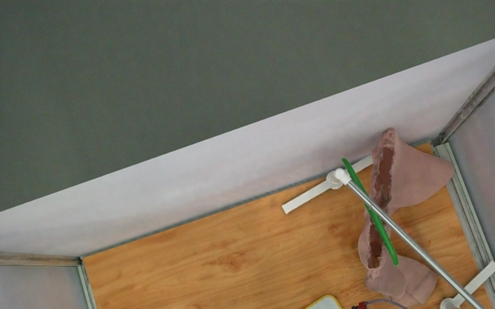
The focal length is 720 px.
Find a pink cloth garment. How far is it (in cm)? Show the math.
Location: (427, 174)
Edge pixels: (372, 160), (430, 196)
Apparent span = √((430 - 372)² + (196 - 160)²) = 68 px
Physical span ≈ 19.7 cm
Depth = focal length · physical span / apparent span = 720 · 19.7 / 68 = 208.6 cm
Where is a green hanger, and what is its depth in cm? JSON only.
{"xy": [384, 236], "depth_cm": 168.4}
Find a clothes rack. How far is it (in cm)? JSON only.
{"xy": [479, 279], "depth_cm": 207.9}
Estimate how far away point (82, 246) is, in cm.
208.6
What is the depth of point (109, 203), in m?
1.592
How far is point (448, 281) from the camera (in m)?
1.579
